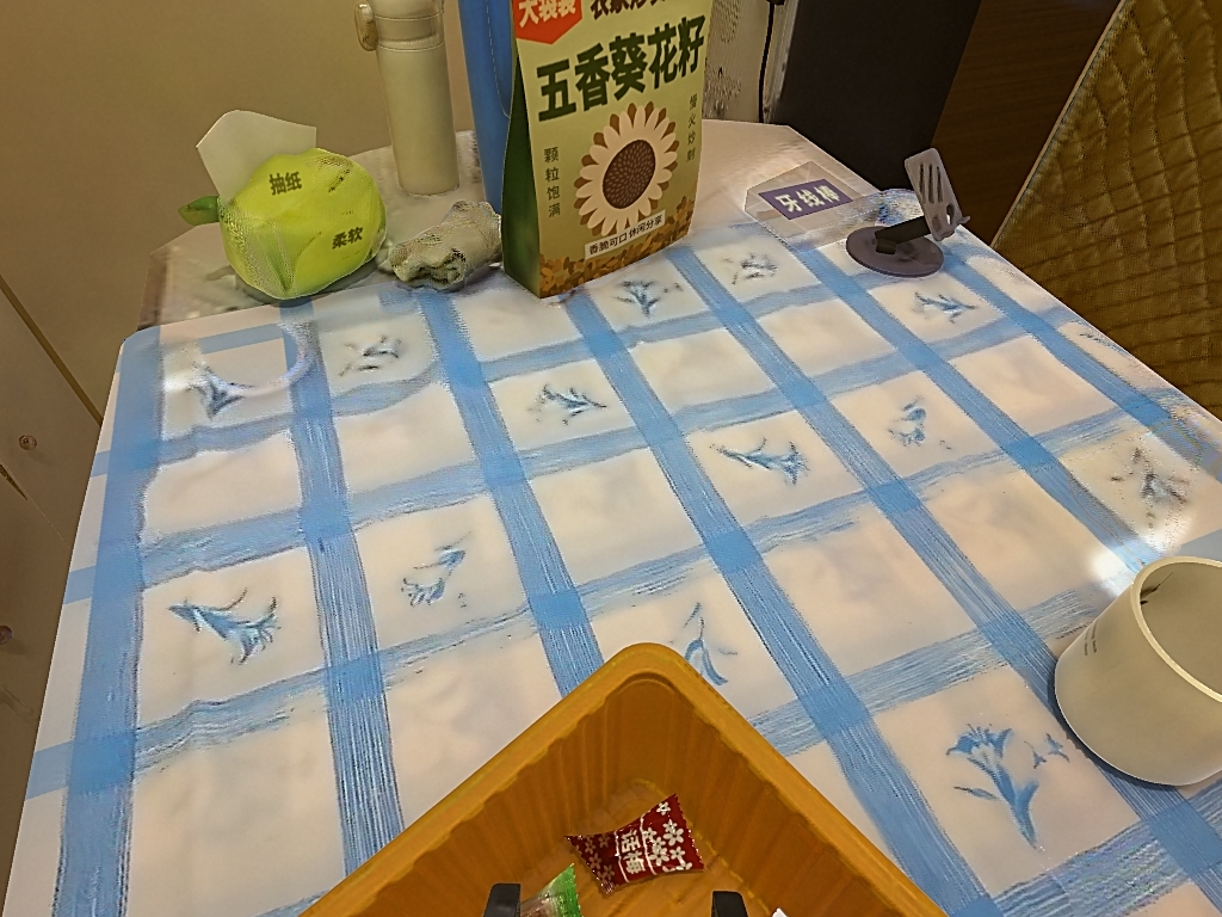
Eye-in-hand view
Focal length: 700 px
- width (the crumpled beige-grey cloth at (449, 253)) (centimeters): 4.7
- closer one (the clear box at (784, 205), the sunflower seed bag at (597, 173)): sunflower seed bag
- the red patterned candy at (659, 834)/the yellow-green tissue pack at (270, 226) farther from lens: yellow-green tissue pack
- the cream insulated bottle at (425, 68) z-depth (centimeters): 67.0
